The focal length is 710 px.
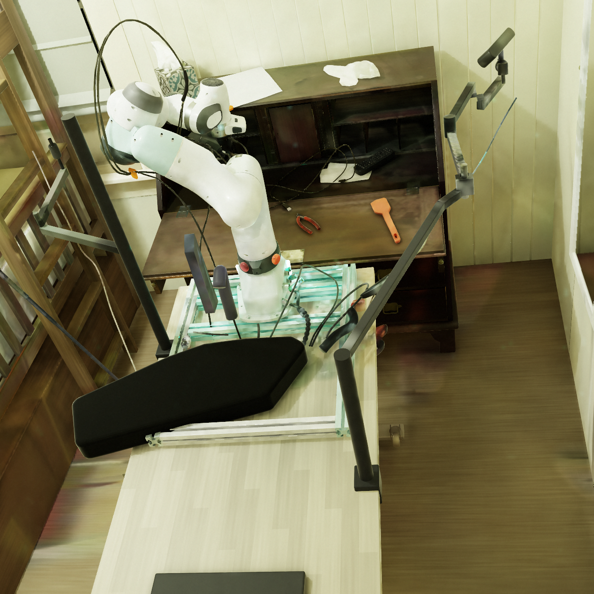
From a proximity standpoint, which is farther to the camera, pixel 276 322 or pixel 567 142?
pixel 567 142

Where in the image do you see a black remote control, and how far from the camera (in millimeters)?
(370, 164), 2478 millimeters

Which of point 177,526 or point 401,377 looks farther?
point 401,377

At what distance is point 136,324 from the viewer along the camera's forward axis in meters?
3.362

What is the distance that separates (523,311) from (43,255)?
6.402ft

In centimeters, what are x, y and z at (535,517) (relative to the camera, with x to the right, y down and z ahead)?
(77.0, 71.2, 228.9)

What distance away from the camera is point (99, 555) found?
2478mm

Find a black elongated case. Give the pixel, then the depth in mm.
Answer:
(245, 376), 1794 mm

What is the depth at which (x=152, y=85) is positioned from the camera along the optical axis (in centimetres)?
277.5

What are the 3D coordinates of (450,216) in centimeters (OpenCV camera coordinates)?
(66.3, -35.0, 306.9)

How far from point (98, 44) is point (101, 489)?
1.681m

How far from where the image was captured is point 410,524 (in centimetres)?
235.0

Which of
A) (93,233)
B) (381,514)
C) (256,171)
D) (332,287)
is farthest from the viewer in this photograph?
(93,233)

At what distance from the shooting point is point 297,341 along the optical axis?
1.853 m

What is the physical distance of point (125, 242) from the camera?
1764 millimetres

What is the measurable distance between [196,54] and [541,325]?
1731 millimetres

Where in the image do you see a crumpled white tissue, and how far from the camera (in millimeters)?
(358, 71), 2477 millimeters

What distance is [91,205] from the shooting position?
10.019 ft

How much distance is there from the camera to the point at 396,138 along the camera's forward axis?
260.9 cm

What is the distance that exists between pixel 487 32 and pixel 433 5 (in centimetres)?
22.0
